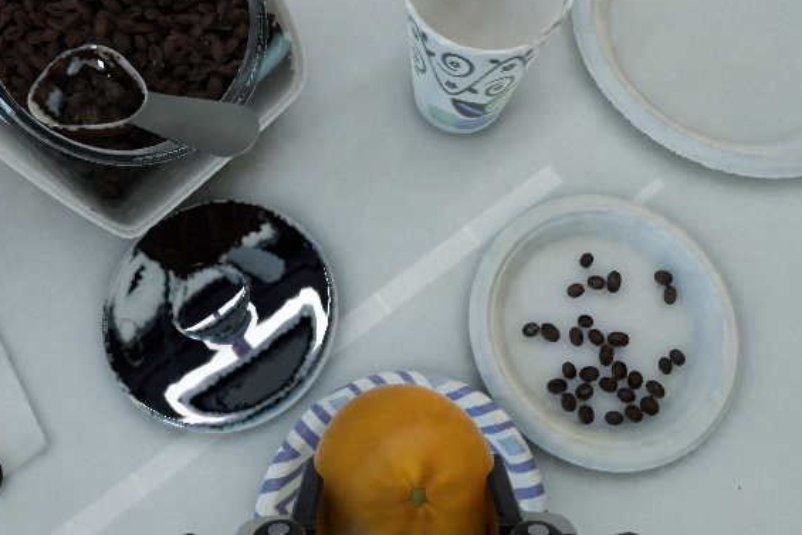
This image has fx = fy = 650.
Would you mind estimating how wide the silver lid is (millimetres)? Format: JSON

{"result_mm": 129}

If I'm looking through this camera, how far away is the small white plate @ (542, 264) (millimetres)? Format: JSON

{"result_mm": 387}

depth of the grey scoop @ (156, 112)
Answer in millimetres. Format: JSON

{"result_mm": 295}

